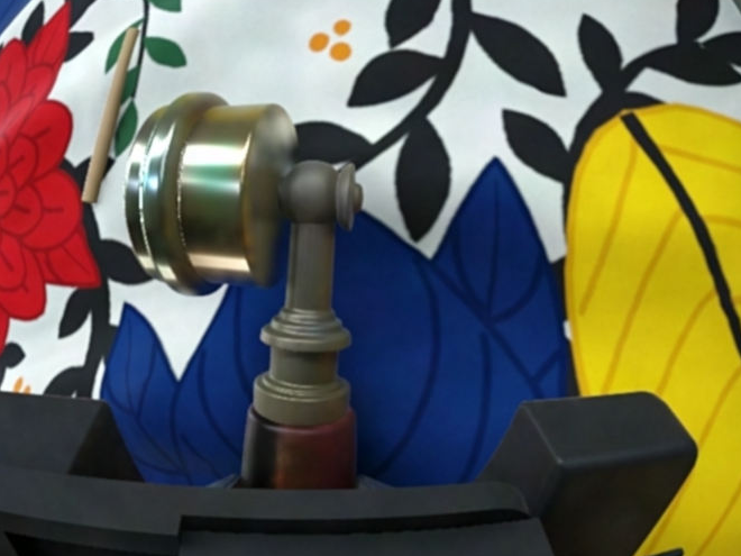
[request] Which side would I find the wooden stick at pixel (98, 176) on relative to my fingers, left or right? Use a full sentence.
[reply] With respect to the fingers, the wooden stick at pixel (98, 176) is located on the left.
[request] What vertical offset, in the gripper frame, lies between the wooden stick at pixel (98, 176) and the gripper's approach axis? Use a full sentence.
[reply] Aligning the fingers with the wooden stick at pixel (98, 176), as seen in the wrist camera, takes a vertical move of 0.06 m up.
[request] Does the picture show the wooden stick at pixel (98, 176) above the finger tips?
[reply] Yes.
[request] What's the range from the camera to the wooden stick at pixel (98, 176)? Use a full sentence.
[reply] The wooden stick at pixel (98, 176) has a depth from the camera of 0.23 m.
